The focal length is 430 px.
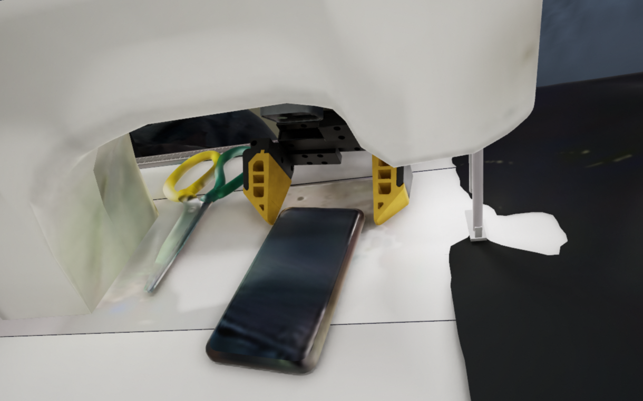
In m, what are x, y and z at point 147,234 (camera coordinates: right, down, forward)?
(-0.171, 0.034, 0.430)

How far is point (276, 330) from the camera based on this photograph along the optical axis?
0.287 metres

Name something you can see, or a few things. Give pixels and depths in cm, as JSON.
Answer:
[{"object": "black smartphone", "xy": [295, 328], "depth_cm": 28.4}]

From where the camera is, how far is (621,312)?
9.65 inches

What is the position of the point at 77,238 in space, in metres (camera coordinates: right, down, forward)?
(-0.190, 0.029, 0.340)

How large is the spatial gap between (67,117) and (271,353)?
187 mm

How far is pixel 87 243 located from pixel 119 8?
20.3cm

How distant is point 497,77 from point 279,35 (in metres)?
0.117

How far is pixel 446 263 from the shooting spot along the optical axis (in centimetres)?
31.8

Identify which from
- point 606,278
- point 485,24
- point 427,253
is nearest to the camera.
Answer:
point 485,24

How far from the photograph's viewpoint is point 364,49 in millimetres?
225

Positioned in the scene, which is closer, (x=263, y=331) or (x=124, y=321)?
(x=263, y=331)

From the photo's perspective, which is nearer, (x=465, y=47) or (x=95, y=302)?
(x=465, y=47)

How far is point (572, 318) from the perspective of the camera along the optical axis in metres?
0.247

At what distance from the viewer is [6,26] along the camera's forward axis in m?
0.227

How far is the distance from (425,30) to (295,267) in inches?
7.56

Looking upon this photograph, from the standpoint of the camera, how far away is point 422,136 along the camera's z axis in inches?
9.93

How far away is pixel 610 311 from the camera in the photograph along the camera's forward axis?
247 mm
